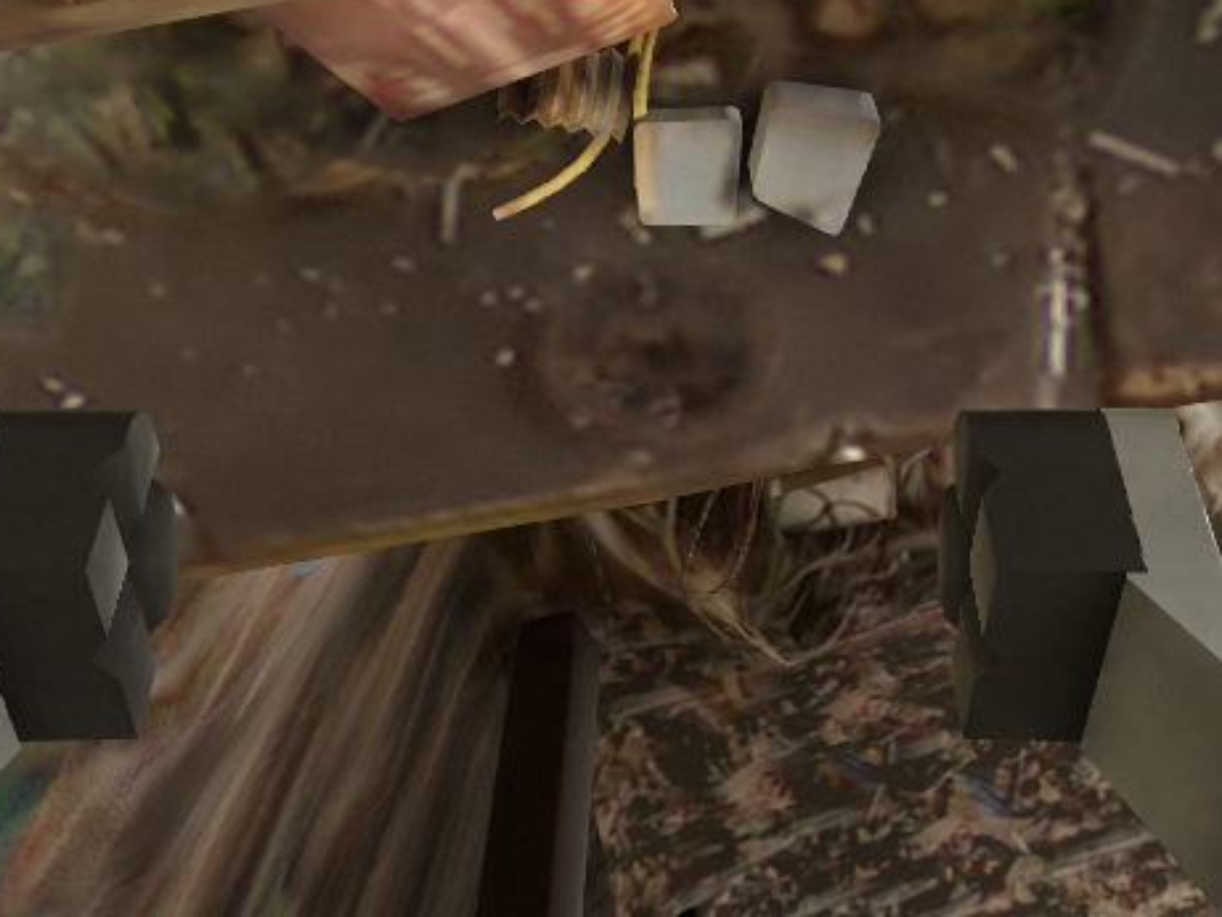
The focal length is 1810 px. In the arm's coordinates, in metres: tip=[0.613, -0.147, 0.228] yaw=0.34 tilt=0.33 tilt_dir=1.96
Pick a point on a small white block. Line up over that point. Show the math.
Small white block: pixel (838, 136)
Spot straight below the gripper: (615, 31)
Error right in the image ~ 0.034 m
Error up in the image ~ -0.021 m
Image right, in the arm's axes = (cos(yaw), sin(yaw)) = (cos(0.34), sin(0.34)) = (0.943, 0.333)
Image up, in the arm's axes = (-sin(yaw), cos(yaw)) = (-0.333, 0.943)
Move = error right * image right + error up * image up = 0.034 * (0.943, 0.333) + (-0.021) * (-0.333, 0.943) = (0.039, -0.008) m
Target = tip + move = (0.613, -0.147) + (0.039, -0.008) = (0.652, -0.155) m
Distance to move = sqrt(0.039**2 + (-0.008)**2) = 0.040 m
Already lined up (within 0.02 m)? 0.040 >= 0.02, so no
